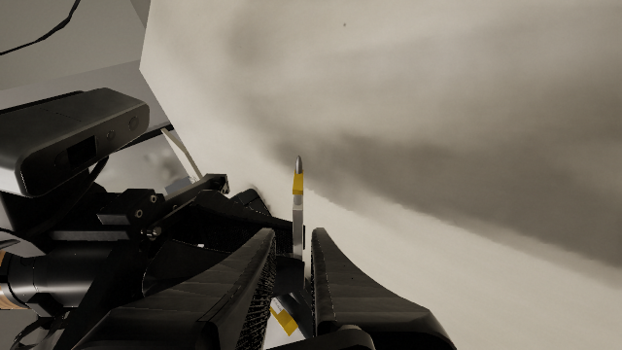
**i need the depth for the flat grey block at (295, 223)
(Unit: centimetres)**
It's about 10.8cm away.

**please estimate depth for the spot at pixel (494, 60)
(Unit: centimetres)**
I'd estimate 6.3cm.

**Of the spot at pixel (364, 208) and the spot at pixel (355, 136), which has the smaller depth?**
The spot at pixel (355, 136) is the nearer one.

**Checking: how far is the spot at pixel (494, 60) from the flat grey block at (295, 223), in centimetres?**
That's roughly 9.4cm.

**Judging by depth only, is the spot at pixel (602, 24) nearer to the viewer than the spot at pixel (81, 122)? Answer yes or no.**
Yes.

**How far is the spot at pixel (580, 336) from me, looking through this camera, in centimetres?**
8.4cm, roughly.

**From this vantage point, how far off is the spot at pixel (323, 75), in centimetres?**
It's roughly 11.6cm from the lens.

